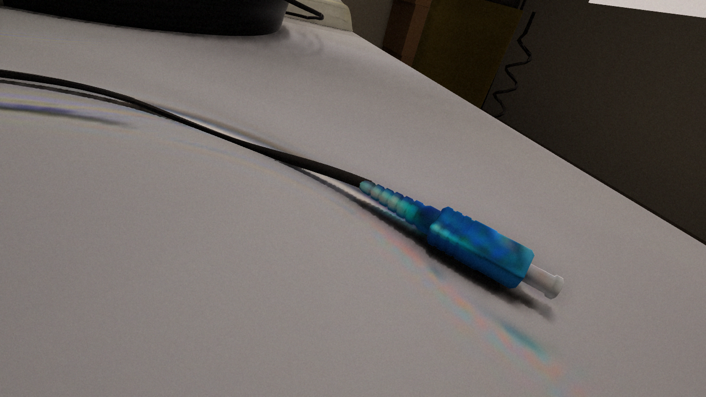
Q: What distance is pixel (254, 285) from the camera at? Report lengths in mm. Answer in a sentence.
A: Measured from the camera, pixel (254, 285) is 63 mm away.
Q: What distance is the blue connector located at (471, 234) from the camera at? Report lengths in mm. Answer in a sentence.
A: Measured from the camera, the blue connector located at (471, 234) is 78 mm away.
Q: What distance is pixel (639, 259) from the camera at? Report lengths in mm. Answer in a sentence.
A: Measured from the camera, pixel (639, 259) is 106 mm away.
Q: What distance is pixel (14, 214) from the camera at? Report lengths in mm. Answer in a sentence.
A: Measured from the camera, pixel (14, 214) is 64 mm away.
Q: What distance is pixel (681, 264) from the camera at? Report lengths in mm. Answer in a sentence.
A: Measured from the camera, pixel (681, 264) is 110 mm away.
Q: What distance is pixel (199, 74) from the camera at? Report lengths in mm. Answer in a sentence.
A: Measured from the camera, pixel (199, 74) is 161 mm away.
